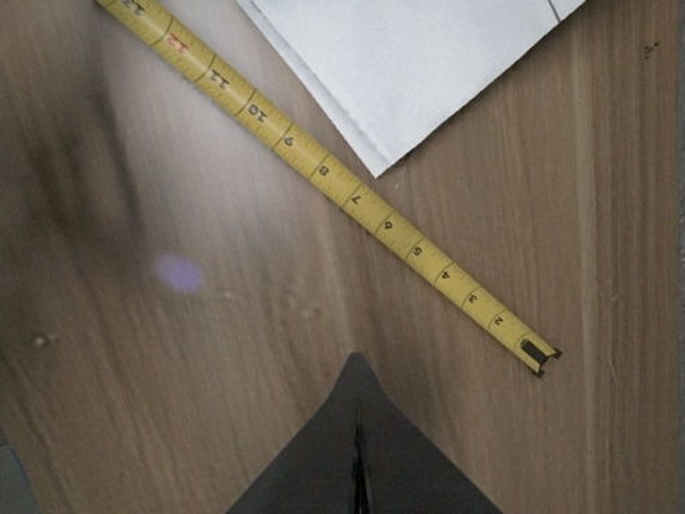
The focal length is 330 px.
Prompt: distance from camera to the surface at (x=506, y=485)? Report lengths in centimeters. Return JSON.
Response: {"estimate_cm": 25.6}

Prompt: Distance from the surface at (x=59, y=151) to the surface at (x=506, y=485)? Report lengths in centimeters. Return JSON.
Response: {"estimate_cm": 37.4}

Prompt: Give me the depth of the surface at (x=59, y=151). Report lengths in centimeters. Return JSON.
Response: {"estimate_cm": 17.6}

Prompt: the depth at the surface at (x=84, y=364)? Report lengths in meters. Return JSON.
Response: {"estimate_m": 0.199}

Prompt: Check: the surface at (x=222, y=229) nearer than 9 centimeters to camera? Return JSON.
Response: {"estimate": false}

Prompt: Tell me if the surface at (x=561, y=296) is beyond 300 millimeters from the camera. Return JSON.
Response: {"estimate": false}

